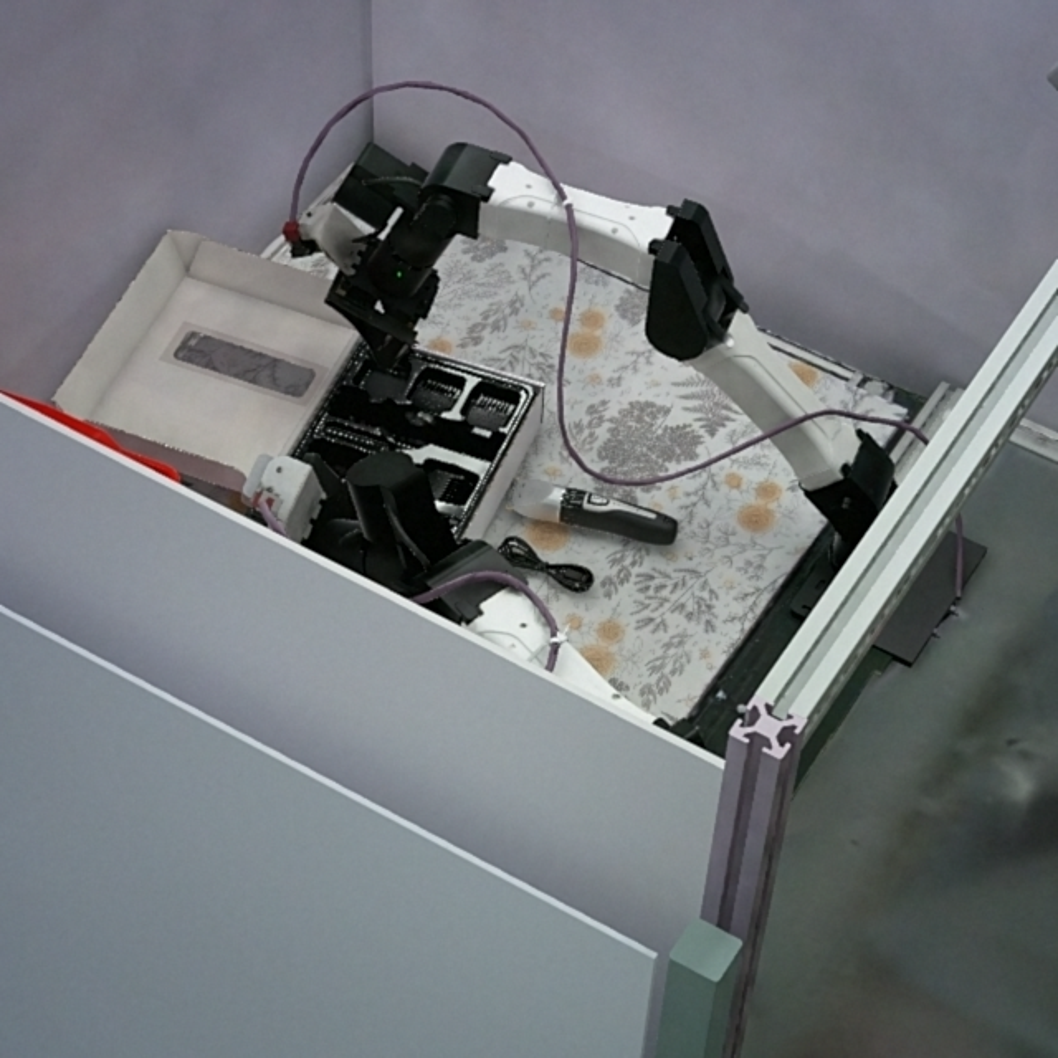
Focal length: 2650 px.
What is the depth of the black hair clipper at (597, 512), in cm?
279.0
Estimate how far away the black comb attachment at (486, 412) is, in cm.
289.1
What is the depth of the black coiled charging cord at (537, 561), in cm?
286.6
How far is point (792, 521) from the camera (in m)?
2.773
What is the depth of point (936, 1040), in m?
2.381
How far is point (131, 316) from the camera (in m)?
2.795
